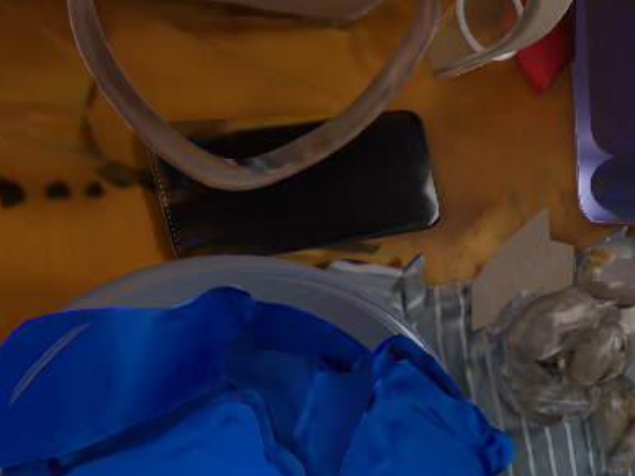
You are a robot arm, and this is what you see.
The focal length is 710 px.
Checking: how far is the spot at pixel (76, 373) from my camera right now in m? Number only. 0.307
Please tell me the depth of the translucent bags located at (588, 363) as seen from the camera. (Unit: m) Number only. 0.459
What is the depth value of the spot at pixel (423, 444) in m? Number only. 0.345
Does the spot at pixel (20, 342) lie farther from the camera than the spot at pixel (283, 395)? no
